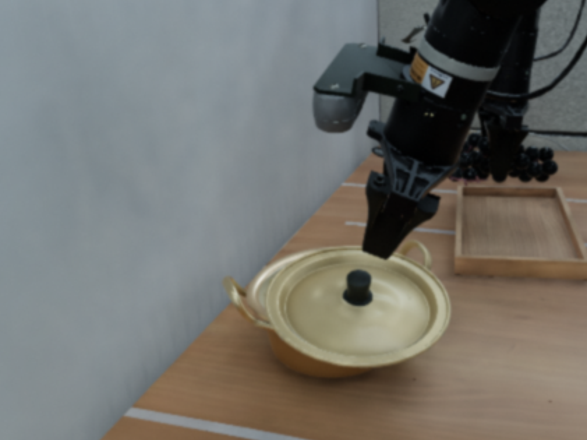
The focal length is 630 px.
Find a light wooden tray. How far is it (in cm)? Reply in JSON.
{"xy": [540, 215], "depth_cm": 90.5}
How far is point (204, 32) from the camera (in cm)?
62.7
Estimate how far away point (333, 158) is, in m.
1.041
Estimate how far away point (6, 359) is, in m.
0.425
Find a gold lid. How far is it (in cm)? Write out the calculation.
Pixel: (354, 324)
Edge pixels: (264, 306), (450, 306)
Size in pixels = 450 - 264 = 186 px
Real size: about 16.8 cm
Distance from the camera = focal length * real size / size in pixels = 630 * 16.8 / 186 = 56.9 cm
